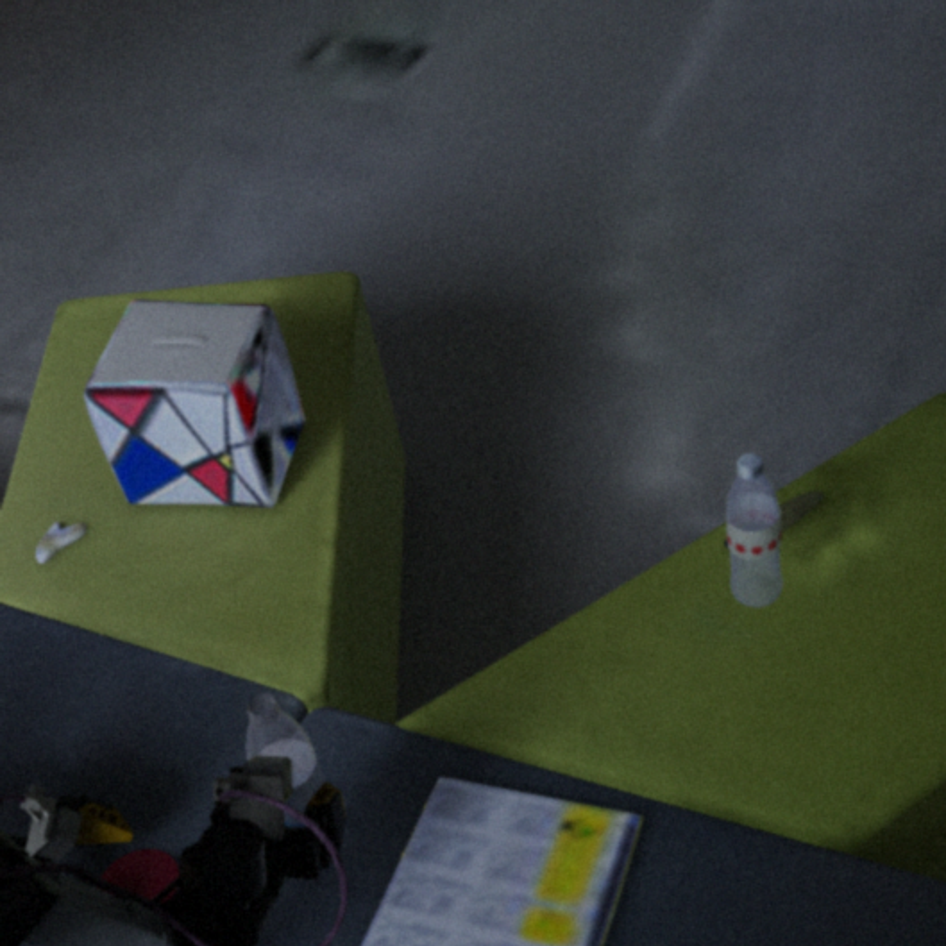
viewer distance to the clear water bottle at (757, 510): 187 cm
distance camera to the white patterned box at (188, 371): 206 cm
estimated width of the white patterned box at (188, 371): 30 cm
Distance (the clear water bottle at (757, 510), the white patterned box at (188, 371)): 77 cm
